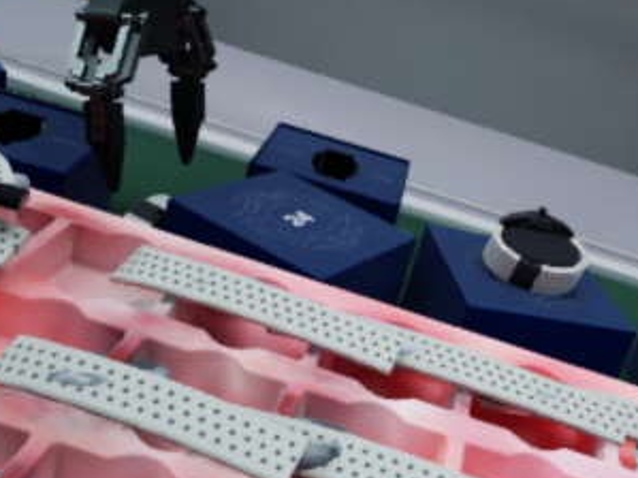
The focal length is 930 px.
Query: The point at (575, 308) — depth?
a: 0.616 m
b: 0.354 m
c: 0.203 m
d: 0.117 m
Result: a
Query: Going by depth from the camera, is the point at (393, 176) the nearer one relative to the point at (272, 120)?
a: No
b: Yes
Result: b
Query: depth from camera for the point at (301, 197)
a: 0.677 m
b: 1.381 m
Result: a
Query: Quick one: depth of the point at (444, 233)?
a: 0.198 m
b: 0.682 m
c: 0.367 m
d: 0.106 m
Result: b
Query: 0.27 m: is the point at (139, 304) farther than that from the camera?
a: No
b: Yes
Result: b
